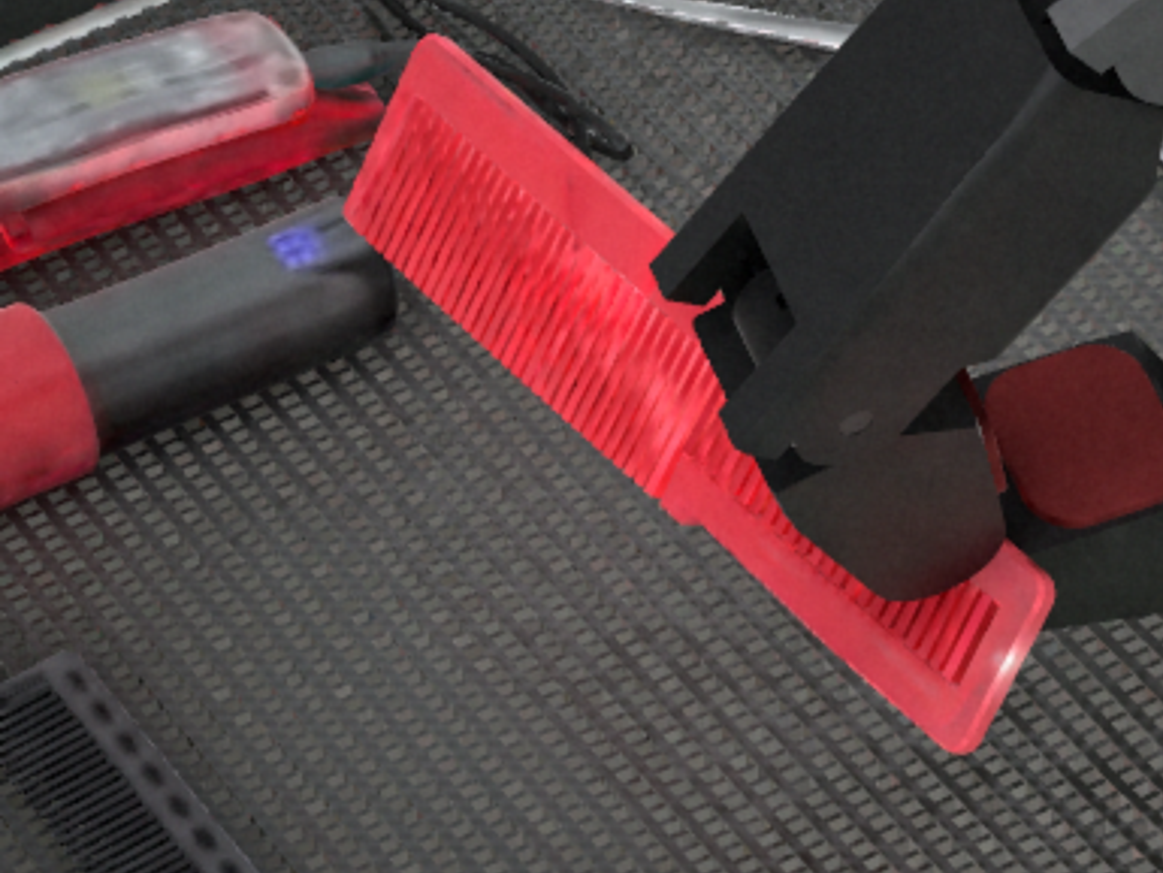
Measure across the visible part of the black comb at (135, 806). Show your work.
Real size ≈ 2.6 cm
Endpoints: (72, 859), (177, 773)
Size in pixels = √((177 − 72)² + (859 − 773)²) = 136 px
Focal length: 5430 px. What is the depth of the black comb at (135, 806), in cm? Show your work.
Distance = focal length × real size ÷ size in pixels = 5430 × 2.6 ÷ 136 = 103.8 cm
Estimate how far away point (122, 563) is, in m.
1.078
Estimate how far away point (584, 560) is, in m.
1.070
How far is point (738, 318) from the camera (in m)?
0.880
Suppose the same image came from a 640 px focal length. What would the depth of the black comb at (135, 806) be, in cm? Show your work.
Distance = focal length × real size ÷ size in pixels = 640 × 2.6 ÷ 136 = 12.2 cm
